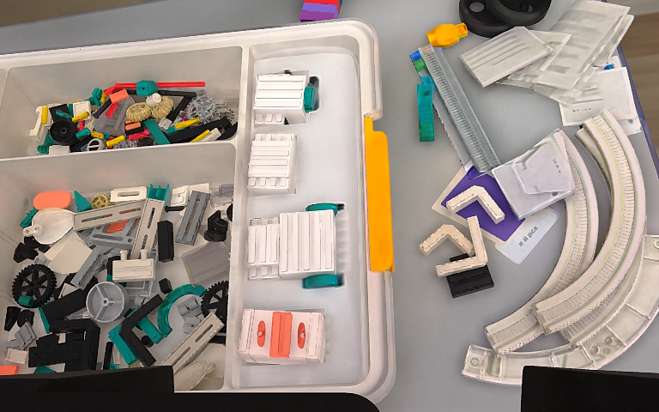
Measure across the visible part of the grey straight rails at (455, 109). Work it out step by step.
Real span ~ 2.9 cm
Edges: (439, 118), (469, 103)
Span in the image = sqrt((469 - 439)**2 + (118 - 103)**2) = 34 px
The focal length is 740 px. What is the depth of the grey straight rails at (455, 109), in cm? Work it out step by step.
Distance = focal length * real span / span in the image = 740 * 2.9 / 34 = 63.1 cm
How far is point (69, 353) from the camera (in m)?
0.578
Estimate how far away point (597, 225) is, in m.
0.572
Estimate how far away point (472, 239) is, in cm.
57.1
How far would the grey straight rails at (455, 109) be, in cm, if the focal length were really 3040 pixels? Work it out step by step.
Distance = focal length * real span / span in the image = 3040 * 2.9 / 34 = 259.3 cm
